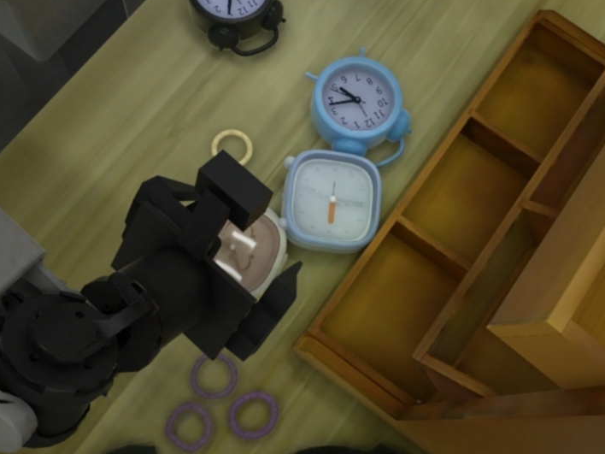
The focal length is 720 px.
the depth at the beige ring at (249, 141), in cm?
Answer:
About 70.6 cm.
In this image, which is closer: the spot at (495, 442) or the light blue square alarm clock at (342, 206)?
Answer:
The spot at (495, 442).
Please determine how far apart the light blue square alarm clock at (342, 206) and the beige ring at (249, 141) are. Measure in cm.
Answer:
About 11.6 cm.
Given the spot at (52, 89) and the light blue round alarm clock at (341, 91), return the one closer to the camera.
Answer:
The light blue round alarm clock at (341, 91).
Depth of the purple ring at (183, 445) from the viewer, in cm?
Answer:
About 62.5 cm.
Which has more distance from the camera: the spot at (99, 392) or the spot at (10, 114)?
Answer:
The spot at (10, 114).
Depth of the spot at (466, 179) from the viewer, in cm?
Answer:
About 71.6 cm.
